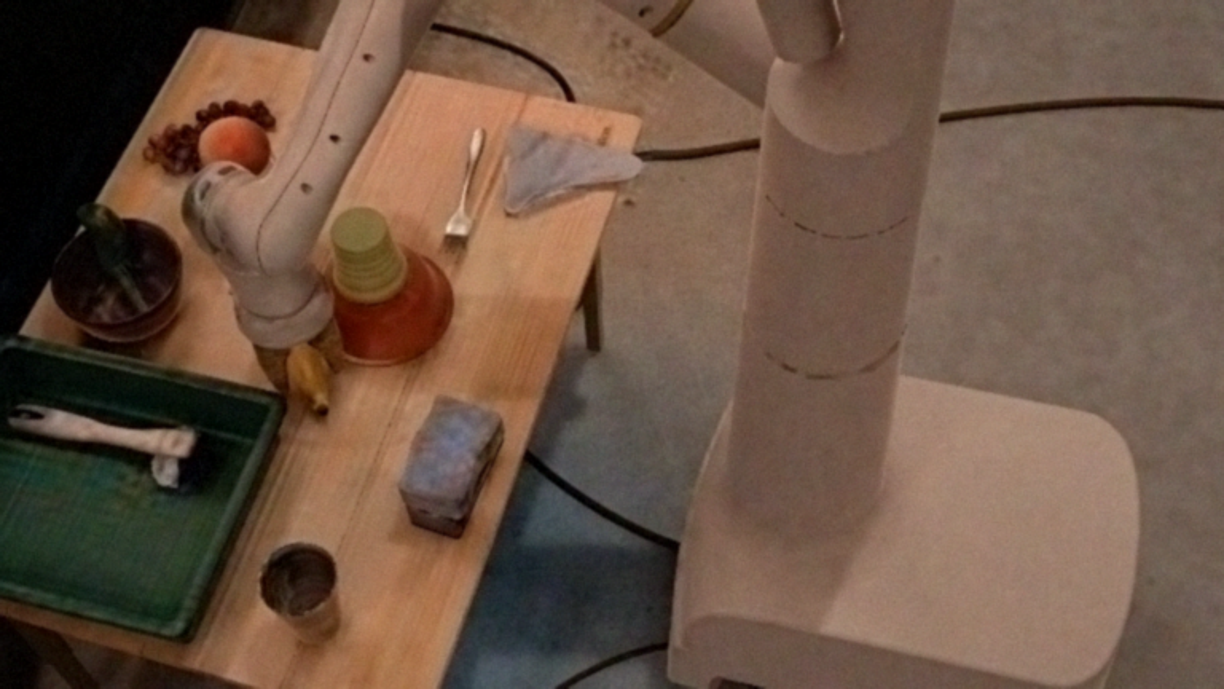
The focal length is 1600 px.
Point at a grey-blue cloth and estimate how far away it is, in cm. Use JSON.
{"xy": [526, 166], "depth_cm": 188.5}
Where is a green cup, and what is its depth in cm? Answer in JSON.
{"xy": [356, 273], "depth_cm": 168.1}
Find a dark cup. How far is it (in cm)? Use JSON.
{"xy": [303, 568], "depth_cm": 156.0}
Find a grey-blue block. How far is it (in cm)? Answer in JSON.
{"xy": [451, 433], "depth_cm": 161.8}
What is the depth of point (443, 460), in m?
1.60
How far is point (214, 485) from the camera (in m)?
1.67
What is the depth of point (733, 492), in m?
1.78
